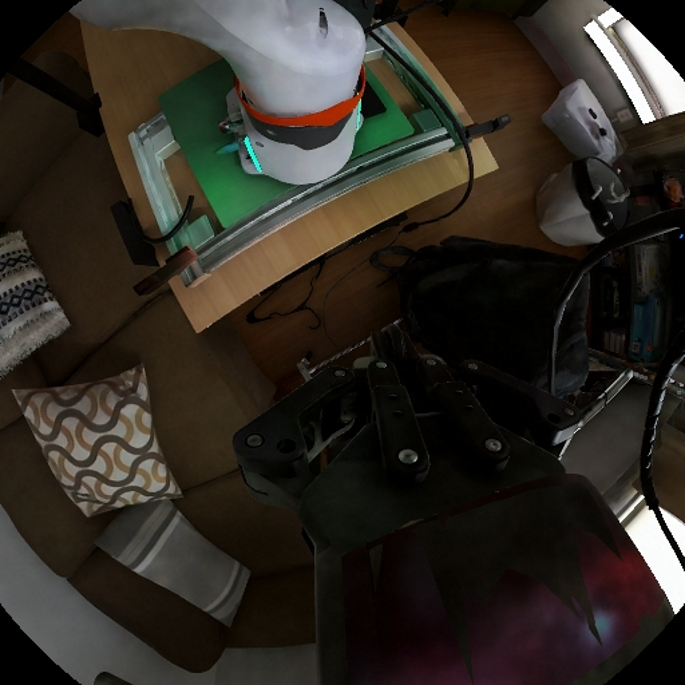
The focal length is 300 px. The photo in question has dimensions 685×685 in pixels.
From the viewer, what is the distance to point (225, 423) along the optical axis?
787mm

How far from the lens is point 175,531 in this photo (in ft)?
2.526

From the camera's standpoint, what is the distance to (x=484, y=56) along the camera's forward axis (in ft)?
3.076

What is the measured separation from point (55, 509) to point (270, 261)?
106.7cm

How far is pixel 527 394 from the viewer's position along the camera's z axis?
10.0 centimetres

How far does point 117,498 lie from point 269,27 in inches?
39.89

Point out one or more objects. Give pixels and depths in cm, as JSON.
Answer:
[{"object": "patterned cushion", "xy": [110, 463], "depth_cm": 58.2}, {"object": "laundry basket", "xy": [578, 190], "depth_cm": 76.6}, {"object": "metal clothes rack", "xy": [593, 355], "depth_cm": 50.4}, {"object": "striped cushion", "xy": [155, 535], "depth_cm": 70.1}]

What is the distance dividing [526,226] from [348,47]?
1.406 meters

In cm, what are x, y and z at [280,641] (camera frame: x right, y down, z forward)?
(-25.3, 121.5, 74.7)

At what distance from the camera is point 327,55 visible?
13.5 centimetres

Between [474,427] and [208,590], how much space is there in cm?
124.4

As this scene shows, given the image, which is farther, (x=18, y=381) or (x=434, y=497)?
(x=18, y=381)

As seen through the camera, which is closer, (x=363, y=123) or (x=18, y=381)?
(x=363, y=123)

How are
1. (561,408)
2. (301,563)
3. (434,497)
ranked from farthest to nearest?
1. (301,563)
2. (561,408)
3. (434,497)

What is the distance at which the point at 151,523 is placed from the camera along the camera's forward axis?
713mm

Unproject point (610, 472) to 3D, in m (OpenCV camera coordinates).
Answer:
(1.306, 0.635, 0.922)

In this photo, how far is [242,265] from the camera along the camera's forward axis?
1.427 feet

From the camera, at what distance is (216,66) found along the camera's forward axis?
308 mm
